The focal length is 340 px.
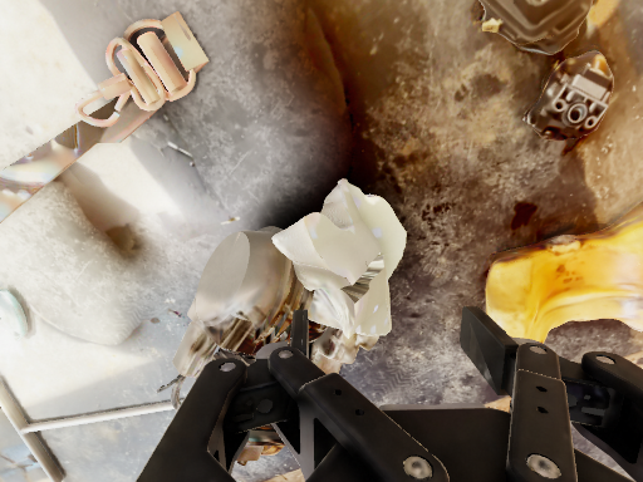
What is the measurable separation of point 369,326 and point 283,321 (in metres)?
0.08

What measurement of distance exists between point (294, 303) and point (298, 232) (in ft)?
0.21

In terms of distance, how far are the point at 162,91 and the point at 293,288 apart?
22.5 cm

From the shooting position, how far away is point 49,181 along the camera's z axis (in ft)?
1.21

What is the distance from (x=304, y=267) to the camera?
0.27 metres

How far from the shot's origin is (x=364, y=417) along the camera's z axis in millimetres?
80

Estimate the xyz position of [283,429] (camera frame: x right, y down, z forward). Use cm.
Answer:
(-1.3, 6.3, 11.1)

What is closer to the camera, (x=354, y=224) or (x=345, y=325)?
(x=345, y=325)

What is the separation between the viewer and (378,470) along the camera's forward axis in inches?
2.69

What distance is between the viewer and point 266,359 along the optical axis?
0.399 ft

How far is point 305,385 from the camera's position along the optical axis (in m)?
0.09

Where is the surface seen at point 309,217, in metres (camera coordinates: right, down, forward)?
(-0.009, -0.017, 0.249)

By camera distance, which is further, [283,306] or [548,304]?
[548,304]

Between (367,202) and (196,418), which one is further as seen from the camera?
(367,202)

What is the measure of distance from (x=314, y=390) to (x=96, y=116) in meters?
0.38

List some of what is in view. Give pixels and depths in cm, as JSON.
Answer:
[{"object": "carburettor", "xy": [588, 87], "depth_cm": 29.9}]

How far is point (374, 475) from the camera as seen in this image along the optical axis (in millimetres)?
70

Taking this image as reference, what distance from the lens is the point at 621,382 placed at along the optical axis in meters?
0.10
